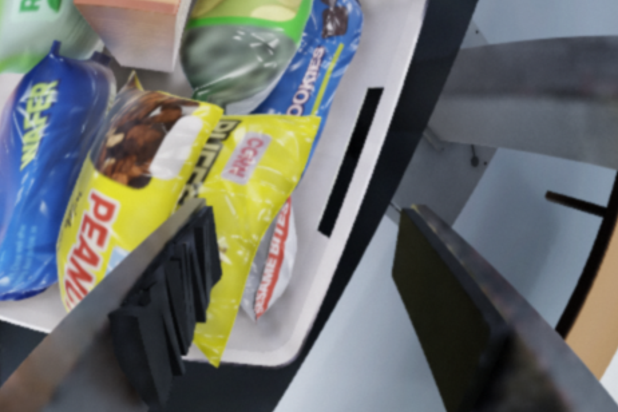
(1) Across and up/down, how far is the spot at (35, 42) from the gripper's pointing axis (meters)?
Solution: Move 0.09 m left and 0.06 m up.
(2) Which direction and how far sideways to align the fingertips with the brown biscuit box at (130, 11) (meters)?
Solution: Looks like 0.06 m left.
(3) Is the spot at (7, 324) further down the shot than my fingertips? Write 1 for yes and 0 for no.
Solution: 1.
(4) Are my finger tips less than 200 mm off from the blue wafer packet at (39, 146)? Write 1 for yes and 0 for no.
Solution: 1
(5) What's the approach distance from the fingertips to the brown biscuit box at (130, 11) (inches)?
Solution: I'd say 1 in.
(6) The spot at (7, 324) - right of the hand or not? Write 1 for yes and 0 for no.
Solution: 0
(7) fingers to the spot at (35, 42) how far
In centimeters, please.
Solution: 11 cm.
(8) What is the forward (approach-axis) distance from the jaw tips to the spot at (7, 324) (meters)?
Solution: That'd be 0.08 m.
